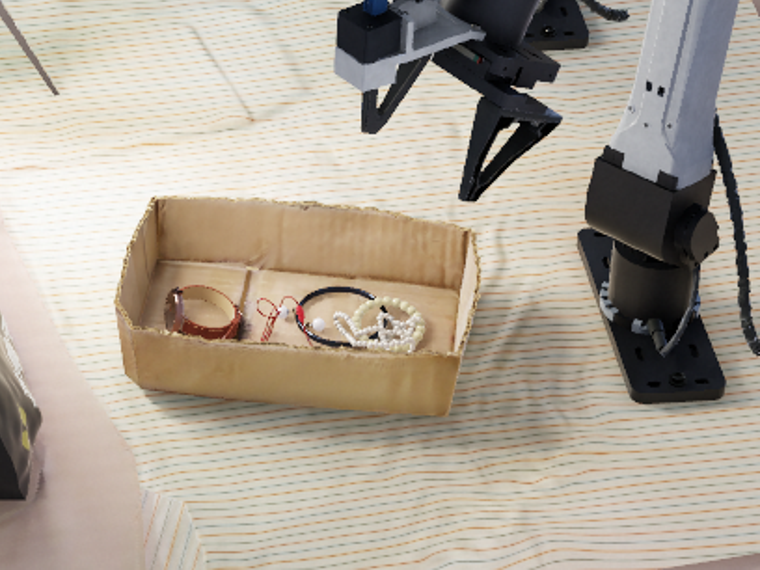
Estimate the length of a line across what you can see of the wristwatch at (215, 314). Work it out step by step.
Physical size ≈ 5.8 cm
Endpoints: (166, 304), (242, 320)
Apparent size = √((242 - 166)² + (320 - 304)²) = 78 px
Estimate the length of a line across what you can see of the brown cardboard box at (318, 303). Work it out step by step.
Physical size ≈ 26.7 cm
Endpoints: (115, 288), (472, 316)
Apparent size = √((472 - 115)² + (316 - 288)²) = 358 px
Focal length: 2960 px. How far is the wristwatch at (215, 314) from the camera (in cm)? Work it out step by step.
Distance = focal length × physical size / apparent size = 2960 × 5.8 / 78 = 220.1 cm
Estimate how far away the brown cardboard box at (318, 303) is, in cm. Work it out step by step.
Distance = focal length × physical size / apparent size = 2960 × 26.7 / 358 = 220.8 cm
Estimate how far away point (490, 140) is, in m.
1.84
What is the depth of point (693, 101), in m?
2.09
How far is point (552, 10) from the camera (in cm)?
256.6
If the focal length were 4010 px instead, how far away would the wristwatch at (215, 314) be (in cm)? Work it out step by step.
Distance = focal length × physical size / apparent size = 4010 × 5.8 / 78 = 298.2 cm
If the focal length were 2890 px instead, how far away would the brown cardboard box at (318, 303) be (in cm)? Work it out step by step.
Distance = focal length × physical size / apparent size = 2890 × 26.7 / 358 = 215.5 cm
